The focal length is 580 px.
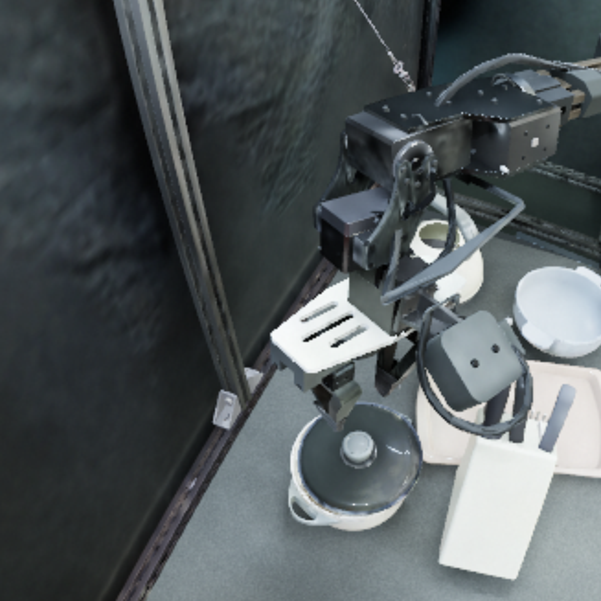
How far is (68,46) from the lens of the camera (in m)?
0.29

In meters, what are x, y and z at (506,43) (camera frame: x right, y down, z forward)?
(0.296, -0.405, 0.786)

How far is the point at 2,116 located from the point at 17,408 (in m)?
0.17

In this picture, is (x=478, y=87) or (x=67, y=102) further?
(x=478, y=87)

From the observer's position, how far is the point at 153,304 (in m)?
0.44

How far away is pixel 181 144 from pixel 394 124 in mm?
150

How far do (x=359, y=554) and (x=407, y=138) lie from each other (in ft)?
1.26

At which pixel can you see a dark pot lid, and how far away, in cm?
[374,473], 48.1 cm

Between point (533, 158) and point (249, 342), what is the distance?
1.272 ft

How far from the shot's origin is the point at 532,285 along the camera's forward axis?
67.7 centimetres

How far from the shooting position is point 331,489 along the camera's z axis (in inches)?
18.87

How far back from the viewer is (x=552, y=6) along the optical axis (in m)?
0.70

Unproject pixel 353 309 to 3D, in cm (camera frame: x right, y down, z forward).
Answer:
(3.6, 0.6, 38.5)

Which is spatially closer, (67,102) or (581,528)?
(67,102)

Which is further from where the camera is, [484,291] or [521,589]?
[484,291]

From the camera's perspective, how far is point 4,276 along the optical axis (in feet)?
0.97

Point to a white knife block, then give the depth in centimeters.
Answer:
(487, 511), 43.9 centimeters

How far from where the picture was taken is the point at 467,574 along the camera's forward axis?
18.78 inches

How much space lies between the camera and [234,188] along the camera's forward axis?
505 millimetres
